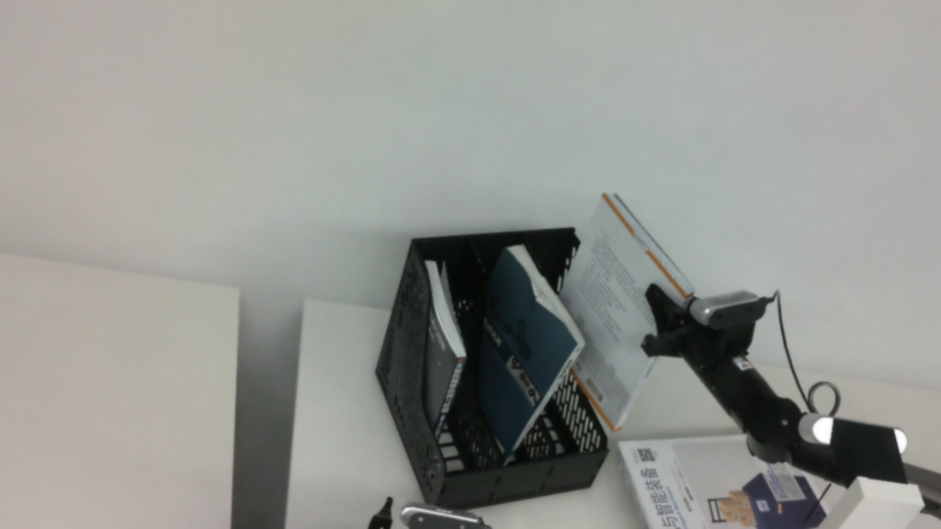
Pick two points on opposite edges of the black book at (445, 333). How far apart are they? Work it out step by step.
True size: about 20.2 cm
Edge pixels: (445, 268), (445, 422)
Apparent size = 422 - 268 = 154 px
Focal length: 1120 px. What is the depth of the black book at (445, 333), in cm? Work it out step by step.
Distance = focal length * true size / apparent size = 1120 * 20.2 / 154 = 146.9 cm
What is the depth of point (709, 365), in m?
1.263
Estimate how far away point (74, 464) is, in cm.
142.3
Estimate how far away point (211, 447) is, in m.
1.489
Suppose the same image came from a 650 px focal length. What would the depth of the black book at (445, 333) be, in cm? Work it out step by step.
Distance = focal length * true size / apparent size = 650 * 20.2 / 154 = 85.3 cm
